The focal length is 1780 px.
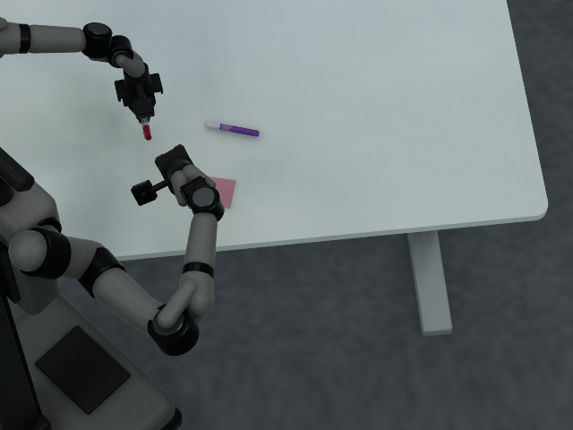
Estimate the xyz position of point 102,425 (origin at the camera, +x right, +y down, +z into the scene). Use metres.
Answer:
(-0.458, 0.522, 4.418)

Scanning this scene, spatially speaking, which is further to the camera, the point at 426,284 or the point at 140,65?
the point at 426,284

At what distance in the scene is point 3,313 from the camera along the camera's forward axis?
3.77m

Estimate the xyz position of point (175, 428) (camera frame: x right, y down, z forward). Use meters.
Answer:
(-0.283, 0.546, 4.544)

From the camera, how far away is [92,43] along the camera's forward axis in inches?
150.47

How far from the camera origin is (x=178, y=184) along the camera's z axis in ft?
11.99

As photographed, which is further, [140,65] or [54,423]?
[54,423]

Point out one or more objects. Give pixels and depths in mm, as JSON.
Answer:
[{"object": "purple glue pen", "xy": [232, 129], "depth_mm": 4116}]

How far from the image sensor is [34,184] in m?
3.52

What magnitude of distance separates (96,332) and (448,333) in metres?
0.94

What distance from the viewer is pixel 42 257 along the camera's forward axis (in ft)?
11.27

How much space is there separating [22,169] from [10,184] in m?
0.04

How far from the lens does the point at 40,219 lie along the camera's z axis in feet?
11.46

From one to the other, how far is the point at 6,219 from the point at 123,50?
554mm

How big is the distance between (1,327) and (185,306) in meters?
0.55

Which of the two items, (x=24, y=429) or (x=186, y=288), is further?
(x=24, y=429)

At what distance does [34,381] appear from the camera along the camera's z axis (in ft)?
14.66

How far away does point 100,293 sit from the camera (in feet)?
11.56
